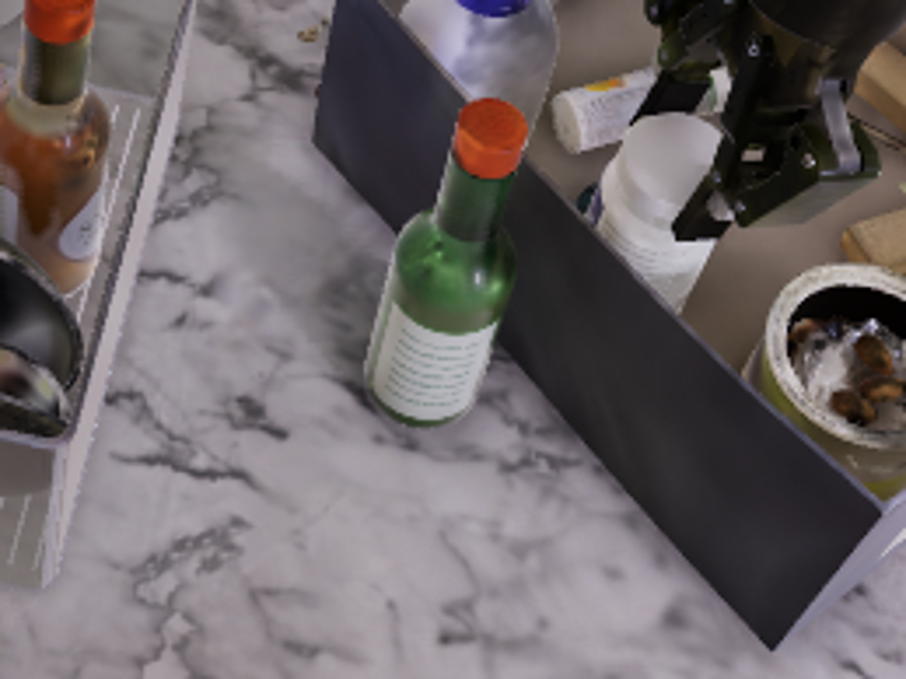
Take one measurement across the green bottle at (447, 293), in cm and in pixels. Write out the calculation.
Actual span ≈ 4.8 cm
Edge pixels: (388, 278), (507, 309)
Span in pixels = √((507 - 388)² + (309 - 278)²) = 123 px
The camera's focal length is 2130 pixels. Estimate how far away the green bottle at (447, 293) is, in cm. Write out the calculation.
Depth = focal length · actual span / span in pixels = 2130 · 4.8 / 123 = 83.1 cm
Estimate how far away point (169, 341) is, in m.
0.895
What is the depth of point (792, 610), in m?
0.820
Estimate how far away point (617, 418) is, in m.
0.858
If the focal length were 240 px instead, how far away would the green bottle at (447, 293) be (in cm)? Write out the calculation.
Depth = focal length · actual span / span in pixels = 240 · 4.8 / 123 = 9.4 cm
